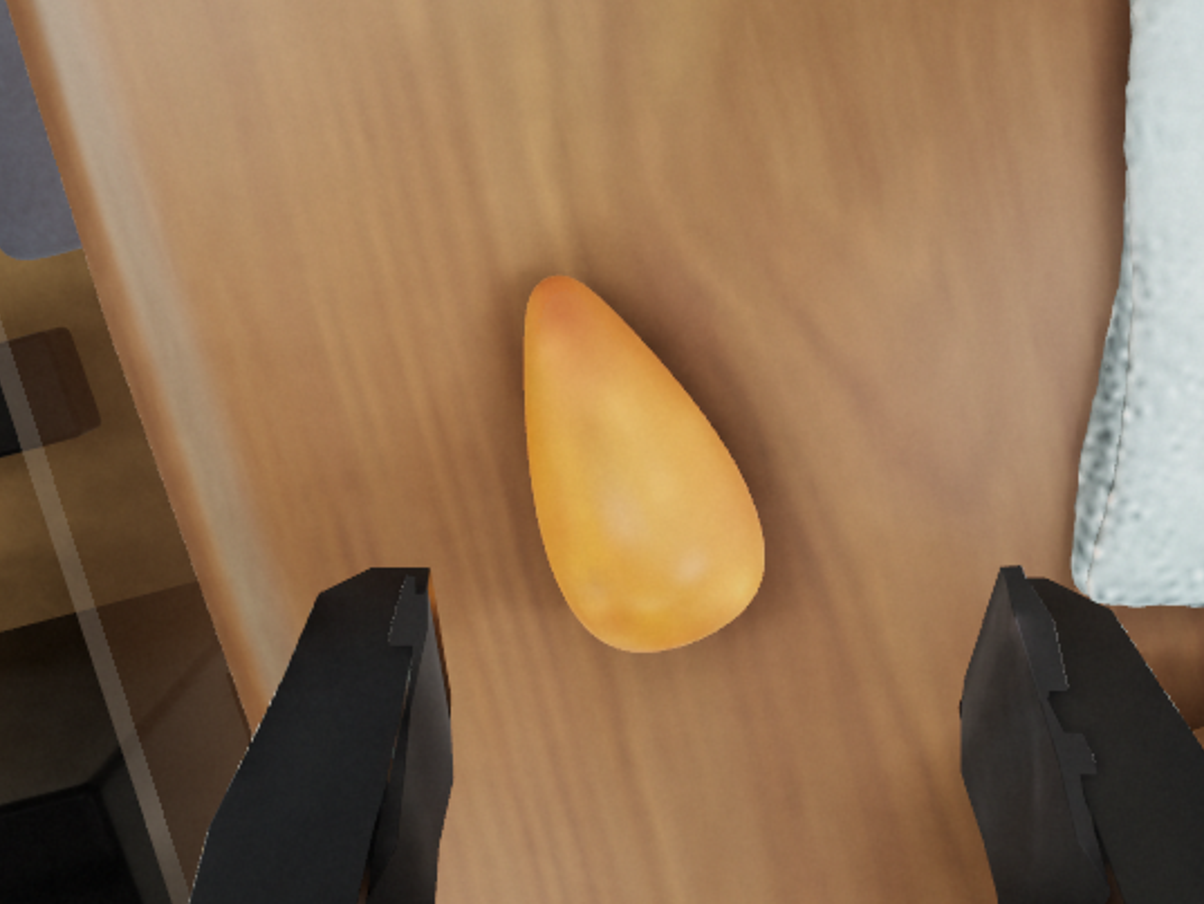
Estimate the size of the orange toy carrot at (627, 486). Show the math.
Physical span ≈ 5.6 cm
Opposite edges: (531, 294), (702, 636)
Span in pixels = √((702 - 531)² + (636 - 294)²) = 382 px
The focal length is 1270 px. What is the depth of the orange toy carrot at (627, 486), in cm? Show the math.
Distance = focal length · physical span / span in pixels = 1270 · 5.6 / 382 = 18.6 cm
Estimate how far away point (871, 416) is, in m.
0.205
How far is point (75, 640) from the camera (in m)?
0.675
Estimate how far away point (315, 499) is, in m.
0.207
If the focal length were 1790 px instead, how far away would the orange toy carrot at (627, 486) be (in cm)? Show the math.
Distance = focal length · physical span / span in pixels = 1790 · 5.6 / 382 = 26.2 cm
